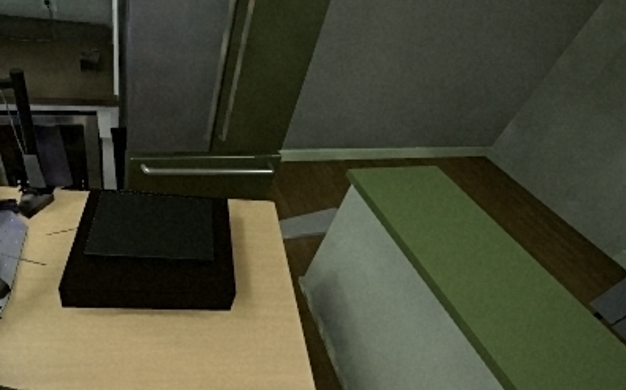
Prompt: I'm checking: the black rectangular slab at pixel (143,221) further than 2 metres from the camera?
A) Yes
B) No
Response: B

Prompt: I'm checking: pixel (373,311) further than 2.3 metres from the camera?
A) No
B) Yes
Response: A

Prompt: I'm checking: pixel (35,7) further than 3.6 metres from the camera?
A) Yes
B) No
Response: B

